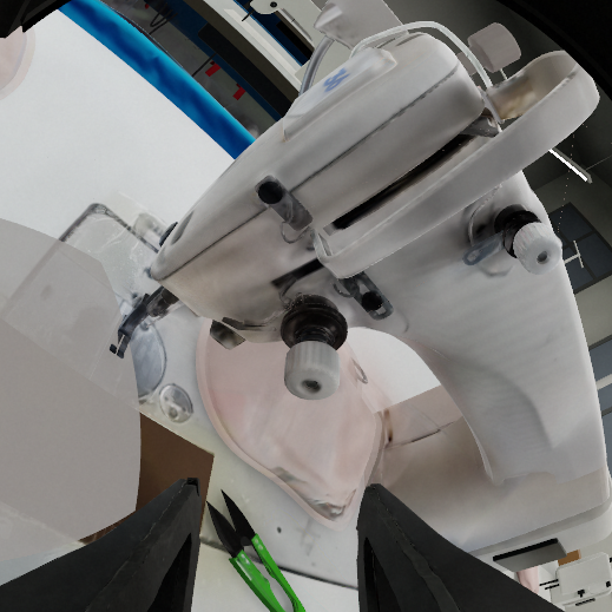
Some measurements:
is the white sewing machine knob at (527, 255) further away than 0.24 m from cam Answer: no
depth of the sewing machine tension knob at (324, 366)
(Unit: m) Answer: 0.128 m
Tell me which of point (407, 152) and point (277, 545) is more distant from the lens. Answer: point (277, 545)
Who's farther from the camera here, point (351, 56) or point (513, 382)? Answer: point (513, 382)
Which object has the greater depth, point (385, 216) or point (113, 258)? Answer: point (113, 258)
